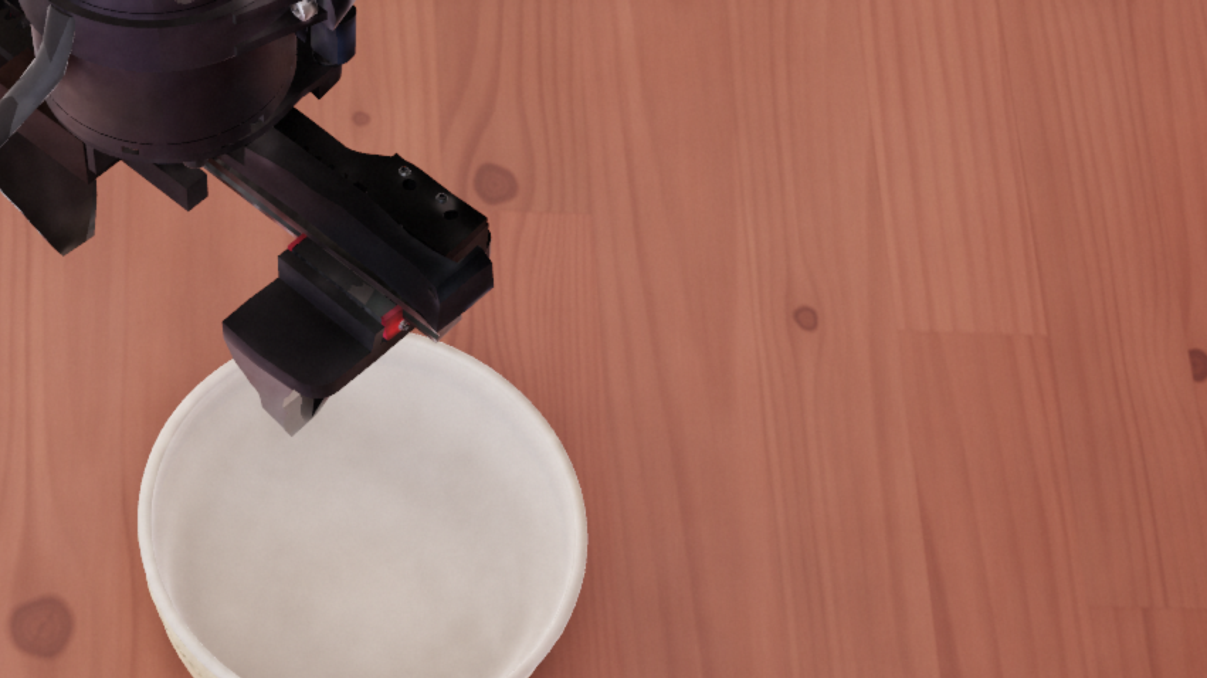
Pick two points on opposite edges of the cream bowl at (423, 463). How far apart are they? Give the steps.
True size ≈ 11.5 cm
Edges: (147, 581), (585, 518)
Apparent size = √((585 - 147)² + (581 - 518)²) = 443 px
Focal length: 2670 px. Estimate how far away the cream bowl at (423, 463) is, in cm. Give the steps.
Depth = focal length · true size / apparent size = 2670 · 11.5 / 443 = 69.3 cm
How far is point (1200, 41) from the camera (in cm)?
86.5
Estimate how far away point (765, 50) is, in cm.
84.3
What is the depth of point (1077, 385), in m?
0.803
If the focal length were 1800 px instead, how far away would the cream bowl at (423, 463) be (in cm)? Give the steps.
Depth = focal length · true size / apparent size = 1800 · 11.5 / 443 = 46.7 cm
